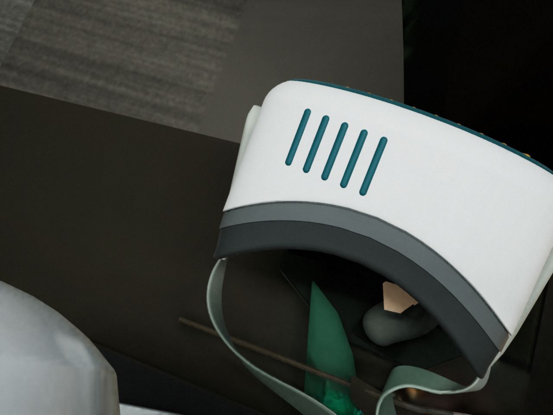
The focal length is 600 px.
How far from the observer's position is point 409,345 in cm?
48.7

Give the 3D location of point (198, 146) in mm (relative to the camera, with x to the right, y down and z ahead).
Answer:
(-77, -61, 593)

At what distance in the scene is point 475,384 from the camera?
36.5 centimetres

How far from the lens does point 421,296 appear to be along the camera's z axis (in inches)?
12.38

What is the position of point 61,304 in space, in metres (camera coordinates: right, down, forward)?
(-0.199, 0.090, 0.552)

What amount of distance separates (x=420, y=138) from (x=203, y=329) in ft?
0.939

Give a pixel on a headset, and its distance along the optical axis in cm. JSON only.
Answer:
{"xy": [322, 194], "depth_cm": 32.1}

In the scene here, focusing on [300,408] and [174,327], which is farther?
[174,327]

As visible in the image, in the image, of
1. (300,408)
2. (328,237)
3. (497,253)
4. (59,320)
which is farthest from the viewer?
(300,408)

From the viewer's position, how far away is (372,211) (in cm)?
31.4

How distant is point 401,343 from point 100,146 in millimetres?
350

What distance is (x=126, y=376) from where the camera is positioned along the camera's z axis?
0.457 metres

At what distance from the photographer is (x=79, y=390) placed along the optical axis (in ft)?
0.386

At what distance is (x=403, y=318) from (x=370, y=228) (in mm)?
161

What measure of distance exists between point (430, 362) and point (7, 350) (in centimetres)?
42.3

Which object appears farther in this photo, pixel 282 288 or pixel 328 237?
pixel 282 288

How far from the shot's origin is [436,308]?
1.028ft

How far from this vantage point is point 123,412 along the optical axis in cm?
44.2
